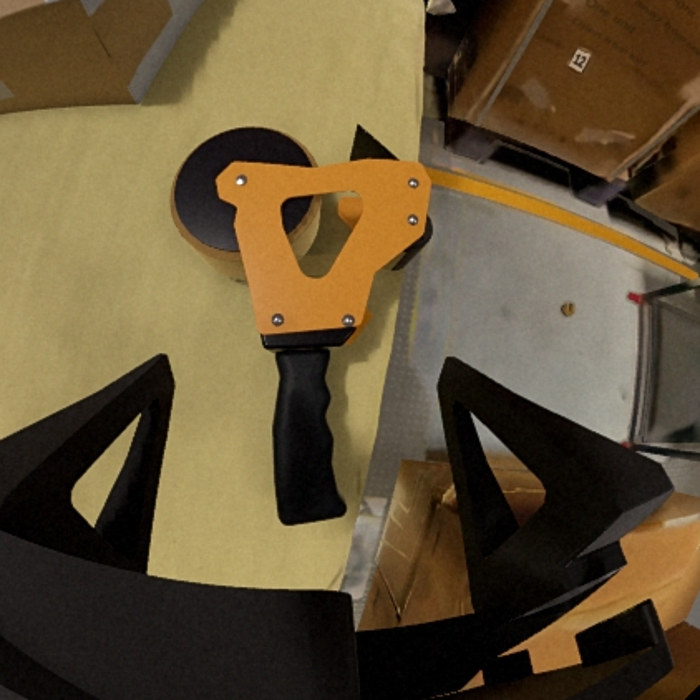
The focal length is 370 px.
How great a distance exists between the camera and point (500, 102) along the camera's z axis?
632 millimetres

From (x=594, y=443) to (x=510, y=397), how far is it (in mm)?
26

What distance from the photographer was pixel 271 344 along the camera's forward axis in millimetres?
199

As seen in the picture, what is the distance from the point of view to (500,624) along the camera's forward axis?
6.9cm

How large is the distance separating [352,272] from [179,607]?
0.190 meters

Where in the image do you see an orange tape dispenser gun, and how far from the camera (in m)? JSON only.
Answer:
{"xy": [234, 186], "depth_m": 0.199}

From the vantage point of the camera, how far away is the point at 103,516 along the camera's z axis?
0.079 meters

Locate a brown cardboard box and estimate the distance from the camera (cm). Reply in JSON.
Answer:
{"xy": [83, 0], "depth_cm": 12.0}

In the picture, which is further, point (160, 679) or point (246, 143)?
point (246, 143)

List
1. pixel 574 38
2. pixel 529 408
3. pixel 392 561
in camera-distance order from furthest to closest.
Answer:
pixel 392 561 → pixel 574 38 → pixel 529 408

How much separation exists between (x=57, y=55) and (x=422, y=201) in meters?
0.340

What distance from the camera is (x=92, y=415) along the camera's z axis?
62 millimetres

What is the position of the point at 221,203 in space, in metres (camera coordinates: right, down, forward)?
(-0.078, -0.089, 0.201)

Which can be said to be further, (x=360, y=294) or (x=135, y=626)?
(x=360, y=294)

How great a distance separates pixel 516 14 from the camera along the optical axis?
392 mm

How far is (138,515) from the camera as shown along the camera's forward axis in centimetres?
8.2

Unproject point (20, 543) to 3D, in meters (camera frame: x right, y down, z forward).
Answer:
(-0.043, 0.028, 0.030)

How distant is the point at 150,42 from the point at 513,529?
43.7cm

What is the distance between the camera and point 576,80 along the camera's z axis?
0.497 metres
